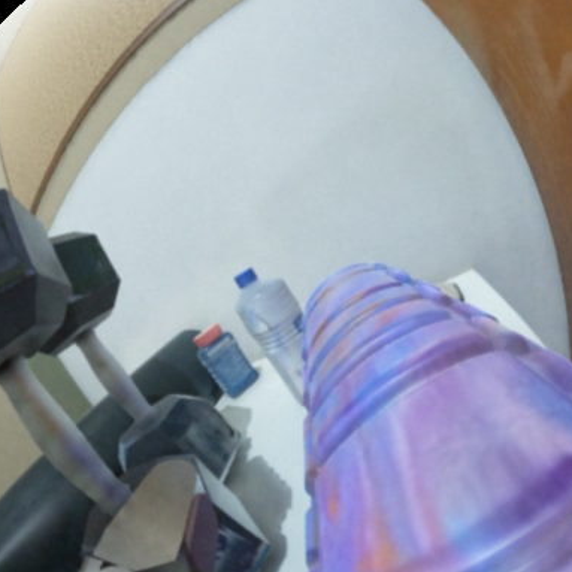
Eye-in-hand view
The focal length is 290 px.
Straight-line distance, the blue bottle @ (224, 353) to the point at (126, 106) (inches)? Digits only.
22.5
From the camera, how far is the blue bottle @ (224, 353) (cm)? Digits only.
47.5
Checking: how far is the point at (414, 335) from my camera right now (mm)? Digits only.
99
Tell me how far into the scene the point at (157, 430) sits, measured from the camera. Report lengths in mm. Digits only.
243
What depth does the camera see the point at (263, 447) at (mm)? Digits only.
300
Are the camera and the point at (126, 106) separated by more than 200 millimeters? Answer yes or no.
Yes.
